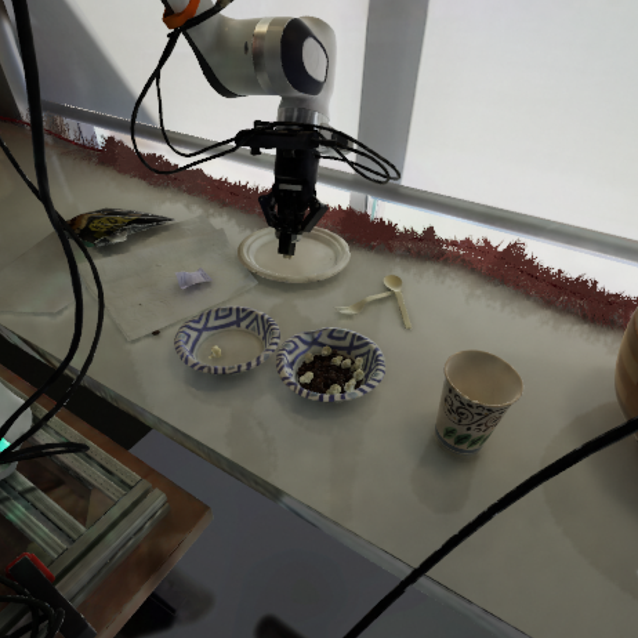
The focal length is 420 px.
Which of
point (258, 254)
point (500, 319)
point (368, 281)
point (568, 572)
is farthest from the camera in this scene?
point (258, 254)

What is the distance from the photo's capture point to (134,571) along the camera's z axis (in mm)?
452

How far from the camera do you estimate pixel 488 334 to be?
688 mm

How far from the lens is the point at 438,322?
0.711 metres

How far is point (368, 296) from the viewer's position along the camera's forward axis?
2.514ft

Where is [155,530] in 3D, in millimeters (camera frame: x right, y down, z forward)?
(-193, 250, 487)

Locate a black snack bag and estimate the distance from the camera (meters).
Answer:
(95, 221), 0.884 meters

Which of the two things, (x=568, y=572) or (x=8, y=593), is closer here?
(x=568, y=572)

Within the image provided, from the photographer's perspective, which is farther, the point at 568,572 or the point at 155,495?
the point at 155,495

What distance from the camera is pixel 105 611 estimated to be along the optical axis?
0.421 m

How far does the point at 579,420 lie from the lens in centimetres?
55.1

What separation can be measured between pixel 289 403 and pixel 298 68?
461mm

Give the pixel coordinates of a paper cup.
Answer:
[461, 412]

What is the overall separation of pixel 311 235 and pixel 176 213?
13.50 inches

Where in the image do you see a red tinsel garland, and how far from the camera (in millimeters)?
[547, 281], 765 millimeters

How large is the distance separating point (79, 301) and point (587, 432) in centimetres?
59.3

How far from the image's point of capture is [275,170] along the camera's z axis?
2.364 ft

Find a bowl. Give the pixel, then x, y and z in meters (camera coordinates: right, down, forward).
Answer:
(286, 366), at (-0.044, 0.066, 0.576)

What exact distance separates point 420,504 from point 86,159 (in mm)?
1337

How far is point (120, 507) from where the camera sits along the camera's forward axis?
0.470 m

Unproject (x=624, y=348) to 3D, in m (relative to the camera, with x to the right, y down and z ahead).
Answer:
(0.360, 0.035, 0.488)
